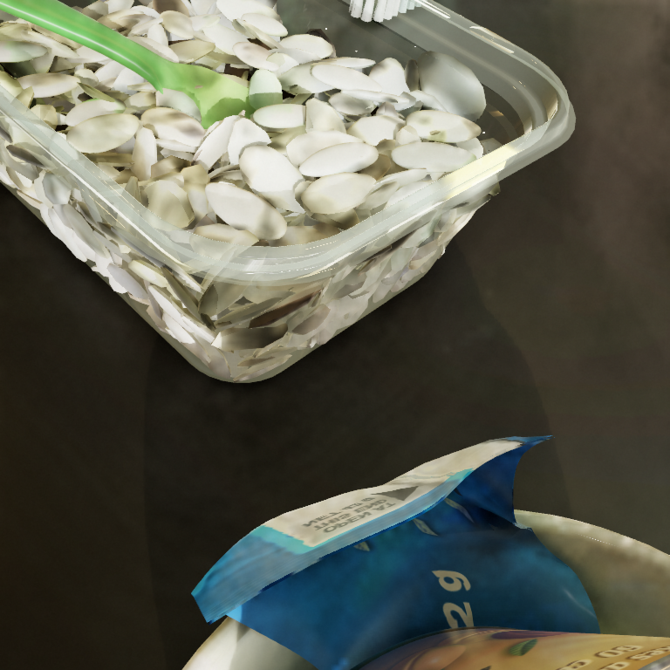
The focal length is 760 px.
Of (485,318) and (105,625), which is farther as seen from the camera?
(485,318)

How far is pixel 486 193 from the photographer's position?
0.209m

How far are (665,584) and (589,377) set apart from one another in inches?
4.75

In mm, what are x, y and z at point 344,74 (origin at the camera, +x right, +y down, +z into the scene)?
(3, -81, 236)

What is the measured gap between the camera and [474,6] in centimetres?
40.0

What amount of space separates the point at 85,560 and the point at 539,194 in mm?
212

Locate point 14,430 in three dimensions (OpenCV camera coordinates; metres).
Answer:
(-0.081, 0.024, 0.193)

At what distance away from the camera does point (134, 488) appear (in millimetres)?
187

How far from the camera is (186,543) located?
0.180 metres

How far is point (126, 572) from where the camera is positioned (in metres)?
0.173

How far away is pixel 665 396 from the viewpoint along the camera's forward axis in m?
0.235

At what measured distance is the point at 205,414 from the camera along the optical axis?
205 mm

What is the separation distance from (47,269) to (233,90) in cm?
8.2

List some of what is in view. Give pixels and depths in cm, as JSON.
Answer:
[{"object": "seed", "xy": [338, 81], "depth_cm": 23.4}]

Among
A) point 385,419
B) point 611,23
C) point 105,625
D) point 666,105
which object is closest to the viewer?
point 105,625

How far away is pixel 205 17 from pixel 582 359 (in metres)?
0.173

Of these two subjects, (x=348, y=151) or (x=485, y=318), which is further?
(x=485, y=318)

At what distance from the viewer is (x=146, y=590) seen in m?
0.171
